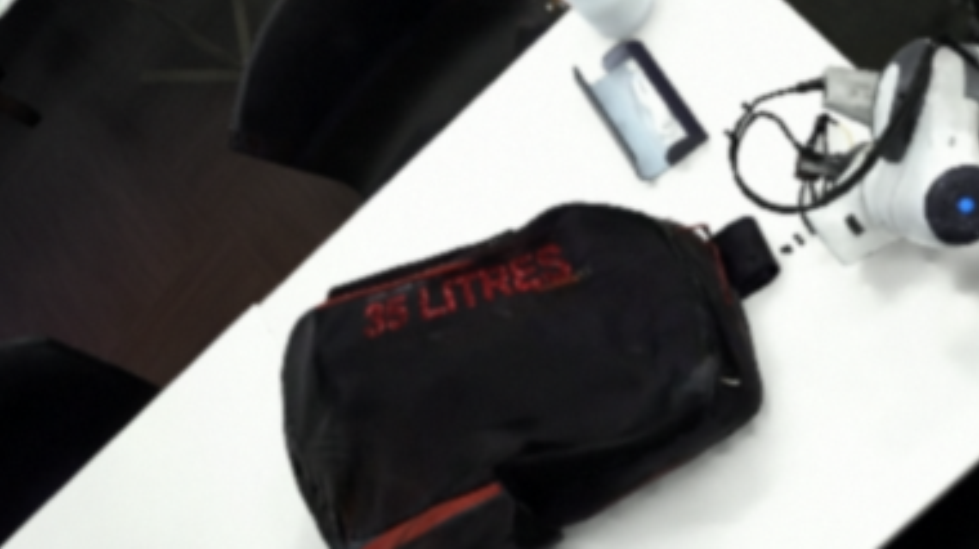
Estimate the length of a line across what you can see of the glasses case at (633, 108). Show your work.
True size ≈ 9.7 cm
Endpoints: (605, 127), (672, 83)
Size in the image = √((672 − 605)² + (127 − 83)²) = 80 px
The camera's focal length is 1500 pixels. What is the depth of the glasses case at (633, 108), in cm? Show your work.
Distance = focal length × true size / size in the image = 1500 × 9.7 / 80 = 181.9 cm
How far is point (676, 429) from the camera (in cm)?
148.5
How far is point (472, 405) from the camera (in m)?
1.565
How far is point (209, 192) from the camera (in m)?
3.165
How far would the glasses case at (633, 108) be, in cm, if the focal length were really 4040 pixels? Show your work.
Distance = focal length × true size / size in the image = 4040 × 9.7 / 80 = 489.9 cm
